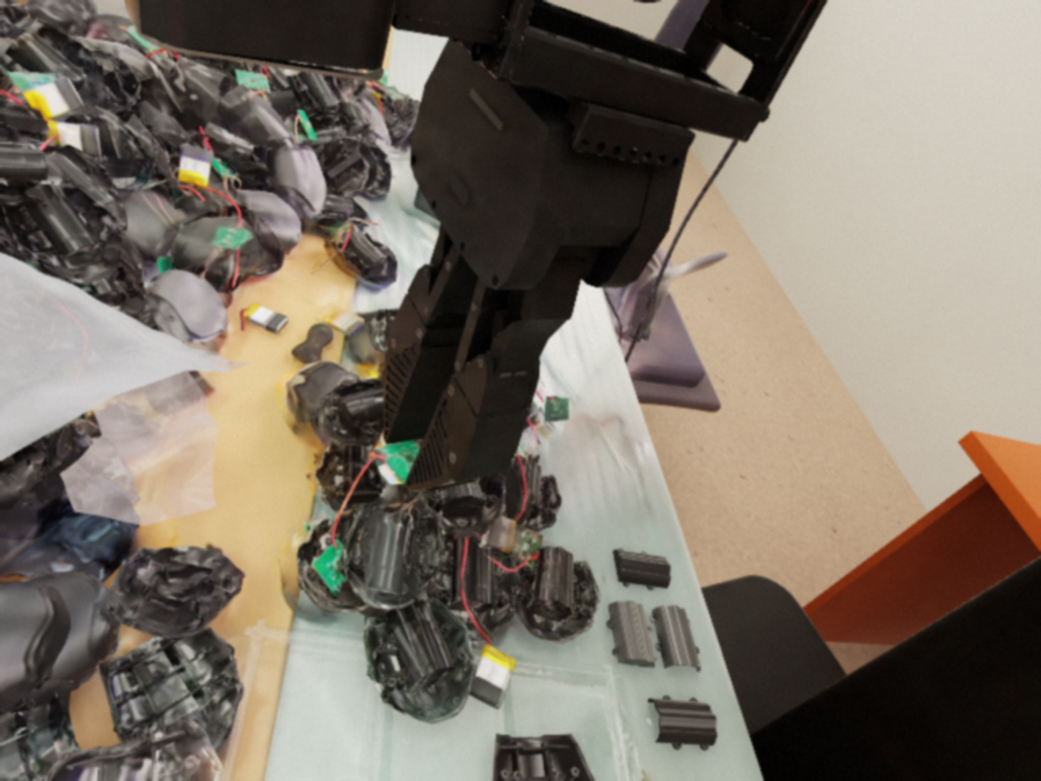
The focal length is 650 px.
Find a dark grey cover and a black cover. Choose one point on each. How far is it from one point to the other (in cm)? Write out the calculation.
Dark grey cover: at (624, 633), depth ≈ 40.1 cm
Black cover: at (686, 728), depth ≈ 37.2 cm
Offset in the image plane ≈ 5.3 cm
Depth offset = 40.1 - 37.2 = 2.9 cm
Distance = √(offset in the image plane² + depth offset²) = √(5.3² + 2.9²) = 6.0 cm
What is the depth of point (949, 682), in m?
0.581
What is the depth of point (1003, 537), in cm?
119.4
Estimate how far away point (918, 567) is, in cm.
124.3
